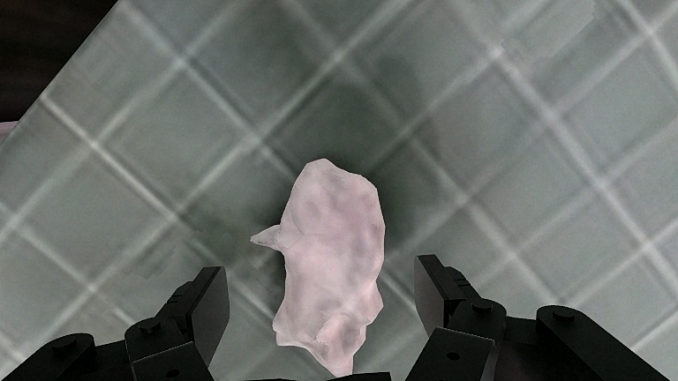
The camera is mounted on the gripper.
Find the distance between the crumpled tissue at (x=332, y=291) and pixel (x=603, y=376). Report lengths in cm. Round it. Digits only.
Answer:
9
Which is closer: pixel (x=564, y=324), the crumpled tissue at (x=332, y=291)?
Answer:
pixel (x=564, y=324)
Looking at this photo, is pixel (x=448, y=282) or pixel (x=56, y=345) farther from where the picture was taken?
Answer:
pixel (x=448, y=282)
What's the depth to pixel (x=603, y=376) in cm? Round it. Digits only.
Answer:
8
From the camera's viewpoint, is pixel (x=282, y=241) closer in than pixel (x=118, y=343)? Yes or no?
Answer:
No
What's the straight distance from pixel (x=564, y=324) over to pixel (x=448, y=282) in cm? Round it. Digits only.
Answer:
3
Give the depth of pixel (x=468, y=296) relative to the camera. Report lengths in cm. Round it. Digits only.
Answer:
12
